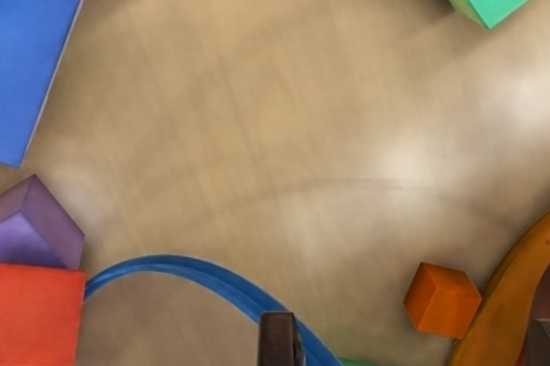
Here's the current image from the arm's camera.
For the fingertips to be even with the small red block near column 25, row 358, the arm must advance ten centimetres.
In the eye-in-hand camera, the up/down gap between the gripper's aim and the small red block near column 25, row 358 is five centimetres down.
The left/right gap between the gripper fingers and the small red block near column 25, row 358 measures twelve centimetres left.
